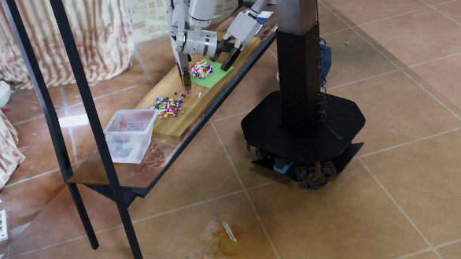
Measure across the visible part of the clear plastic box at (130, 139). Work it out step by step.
True size ≈ 23.4 cm
Edge pixels: (130, 109), (130, 162)
Size in the image = 162 − 109 = 53 px
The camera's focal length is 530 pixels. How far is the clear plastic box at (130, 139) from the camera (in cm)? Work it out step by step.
Distance from the camera = focal length × true size / size in the image = 530 × 23.4 / 53 = 234.0 cm
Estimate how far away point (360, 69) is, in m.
3.263
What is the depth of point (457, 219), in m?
2.253
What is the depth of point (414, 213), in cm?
231.6
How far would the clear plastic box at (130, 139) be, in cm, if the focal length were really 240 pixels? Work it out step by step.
Distance from the camera = focal length × true size / size in the image = 240 × 23.4 / 53 = 106.0 cm
